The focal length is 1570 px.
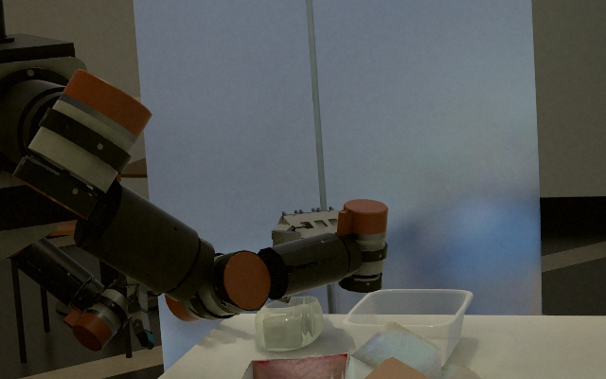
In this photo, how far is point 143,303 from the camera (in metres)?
2.790

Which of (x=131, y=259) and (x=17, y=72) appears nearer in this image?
(x=131, y=259)

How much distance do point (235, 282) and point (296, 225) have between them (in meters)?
0.393

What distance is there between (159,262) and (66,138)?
0.227 m

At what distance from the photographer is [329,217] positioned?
265.7 cm

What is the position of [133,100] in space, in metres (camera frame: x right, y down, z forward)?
(-0.230, -0.120, 2.130)

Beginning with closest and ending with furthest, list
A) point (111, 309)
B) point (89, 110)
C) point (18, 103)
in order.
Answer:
point (89, 110)
point (18, 103)
point (111, 309)

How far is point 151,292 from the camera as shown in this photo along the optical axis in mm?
2891

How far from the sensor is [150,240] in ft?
7.174

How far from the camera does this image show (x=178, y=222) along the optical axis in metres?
2.239

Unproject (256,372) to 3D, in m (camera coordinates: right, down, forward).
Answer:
(-0.068, 0.267, 2.290)

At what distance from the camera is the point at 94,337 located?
2.916 meters

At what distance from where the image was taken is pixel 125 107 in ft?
6.975

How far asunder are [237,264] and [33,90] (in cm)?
39.0

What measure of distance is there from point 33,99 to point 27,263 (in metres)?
0.772

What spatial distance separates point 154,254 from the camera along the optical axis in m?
2.195

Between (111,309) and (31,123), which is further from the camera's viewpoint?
(111,309)
